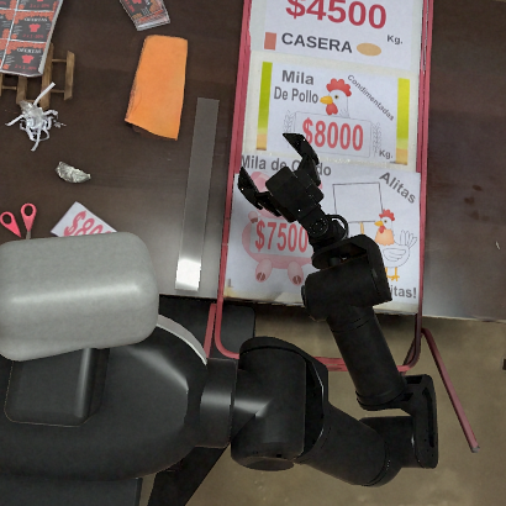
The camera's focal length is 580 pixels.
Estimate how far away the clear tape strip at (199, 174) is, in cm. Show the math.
True span ≈ 43.2 cm
Edges: (186, 290), (209, 98)
Apparent span = √((209 - 186)² + (290 - 98)²) = 193 px
Depth = focal length · true span / apparent span = 580 · 43.2 / 193 = 129.8 cm
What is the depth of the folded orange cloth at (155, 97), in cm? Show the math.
True span ≈ 23.9 cm
Edges: (150, 138), (164, 35)
Apparent span = √((164 - 150)² + (138 - 35)²) = 104 px
Depth = focal length · true span / apparent span = 580 · 23.9 / 104 = 133.3 cm
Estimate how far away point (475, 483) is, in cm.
201.1
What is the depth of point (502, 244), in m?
1.35
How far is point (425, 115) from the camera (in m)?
1.35
